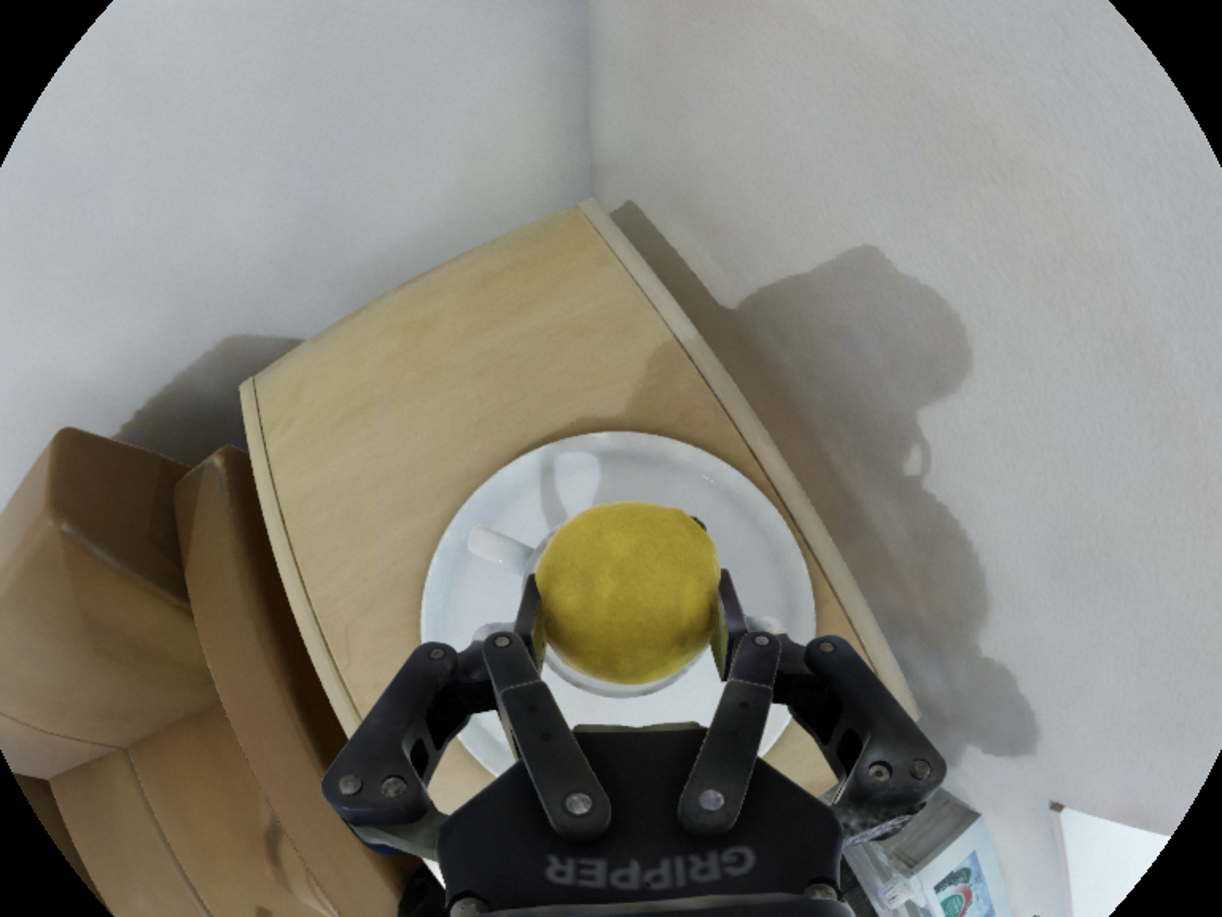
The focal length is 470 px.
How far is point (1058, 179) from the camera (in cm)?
11.3
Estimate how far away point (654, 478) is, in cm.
32.4
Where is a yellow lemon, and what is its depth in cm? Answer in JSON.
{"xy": [594, 575], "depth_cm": 13.7}
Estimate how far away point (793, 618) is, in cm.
29.5
